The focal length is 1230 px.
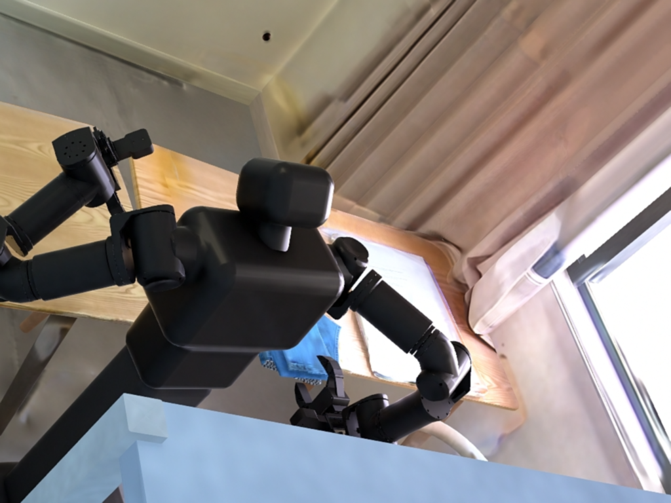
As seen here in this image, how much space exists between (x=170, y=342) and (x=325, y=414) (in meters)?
0.537

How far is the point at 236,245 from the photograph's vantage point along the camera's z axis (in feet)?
7.386

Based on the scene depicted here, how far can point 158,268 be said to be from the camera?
7.094 ft

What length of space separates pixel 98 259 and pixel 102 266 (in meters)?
0.014

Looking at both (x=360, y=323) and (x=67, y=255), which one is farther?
(x=360, y=323)

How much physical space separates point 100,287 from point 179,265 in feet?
0.494

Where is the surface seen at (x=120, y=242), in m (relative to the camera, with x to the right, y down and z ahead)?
(-0.380, -0.017, 2.184)

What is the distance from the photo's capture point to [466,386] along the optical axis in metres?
2.598

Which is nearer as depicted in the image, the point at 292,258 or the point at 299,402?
the point at 292,258

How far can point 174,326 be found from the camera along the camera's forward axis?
2269 mm

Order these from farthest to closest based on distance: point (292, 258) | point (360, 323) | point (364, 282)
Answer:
point (360, 323)
point (364, 282)
point (292, 258)

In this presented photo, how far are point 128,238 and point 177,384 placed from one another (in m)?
0.358

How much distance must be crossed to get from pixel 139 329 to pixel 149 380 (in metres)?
0.104

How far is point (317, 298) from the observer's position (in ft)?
7.748

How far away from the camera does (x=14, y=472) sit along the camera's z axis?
2768mm

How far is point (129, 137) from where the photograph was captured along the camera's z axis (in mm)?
2480

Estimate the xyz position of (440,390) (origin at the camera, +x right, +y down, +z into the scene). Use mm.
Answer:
(210, 280, 2480)

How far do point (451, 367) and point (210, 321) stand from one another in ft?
1.738

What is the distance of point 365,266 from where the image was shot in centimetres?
249.2

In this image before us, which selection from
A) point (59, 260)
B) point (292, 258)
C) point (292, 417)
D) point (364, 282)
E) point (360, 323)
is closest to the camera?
point (59, 260)

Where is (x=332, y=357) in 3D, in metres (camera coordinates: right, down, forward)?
(-0.007, 0.257, 2.971)

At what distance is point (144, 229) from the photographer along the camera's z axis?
2186 mm

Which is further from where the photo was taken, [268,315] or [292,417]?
[292,417]
